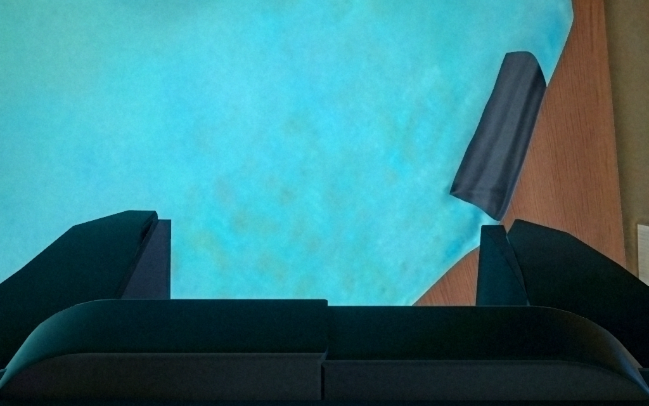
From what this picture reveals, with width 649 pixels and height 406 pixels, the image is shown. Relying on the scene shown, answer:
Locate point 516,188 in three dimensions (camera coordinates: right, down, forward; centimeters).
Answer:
(6.7, -0.5, 23.9)

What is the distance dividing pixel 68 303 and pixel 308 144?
0.11 m

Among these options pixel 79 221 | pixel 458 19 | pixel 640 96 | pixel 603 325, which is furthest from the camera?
pixel 640 96

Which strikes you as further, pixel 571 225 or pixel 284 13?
pixel 571 225

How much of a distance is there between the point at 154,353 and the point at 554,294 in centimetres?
5.6

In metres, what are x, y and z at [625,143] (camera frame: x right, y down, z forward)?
(0.118, -0.023, 0.271)

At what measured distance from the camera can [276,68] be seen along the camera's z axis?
0.17m

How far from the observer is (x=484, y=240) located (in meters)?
0.09

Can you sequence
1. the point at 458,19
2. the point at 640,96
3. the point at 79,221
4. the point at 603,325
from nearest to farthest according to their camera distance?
the point at 603,325
the point at 79,221
the point at 458,19
the point at 640,96

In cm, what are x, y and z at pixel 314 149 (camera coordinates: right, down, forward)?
(-0.3, -1.4, 18.1)

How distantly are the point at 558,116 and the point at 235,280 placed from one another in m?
0.14

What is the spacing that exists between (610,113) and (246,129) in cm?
16.1

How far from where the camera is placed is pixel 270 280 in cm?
18.2

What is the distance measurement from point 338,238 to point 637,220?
155mm

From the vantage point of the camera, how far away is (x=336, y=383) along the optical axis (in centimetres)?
2.3

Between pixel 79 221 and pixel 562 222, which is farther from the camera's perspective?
pixel 562 222

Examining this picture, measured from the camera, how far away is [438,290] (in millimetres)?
226

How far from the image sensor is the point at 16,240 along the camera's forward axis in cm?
14.1

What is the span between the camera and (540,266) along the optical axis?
7.5cm

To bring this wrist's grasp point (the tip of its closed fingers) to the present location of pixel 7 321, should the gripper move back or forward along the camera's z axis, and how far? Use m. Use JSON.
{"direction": "back", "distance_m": 0.030}

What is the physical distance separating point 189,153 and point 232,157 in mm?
12

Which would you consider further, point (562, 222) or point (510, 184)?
point (562, 222)

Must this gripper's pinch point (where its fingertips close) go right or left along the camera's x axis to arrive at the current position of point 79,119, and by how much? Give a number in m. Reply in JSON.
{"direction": "left", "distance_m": 0.051}

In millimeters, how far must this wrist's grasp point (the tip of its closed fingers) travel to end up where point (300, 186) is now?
85

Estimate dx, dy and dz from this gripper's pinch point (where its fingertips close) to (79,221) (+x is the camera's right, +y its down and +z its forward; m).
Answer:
(-0.053, -0.005, 0.050)

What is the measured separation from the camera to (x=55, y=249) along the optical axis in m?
0.08

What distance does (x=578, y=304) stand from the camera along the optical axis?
0.07 metres
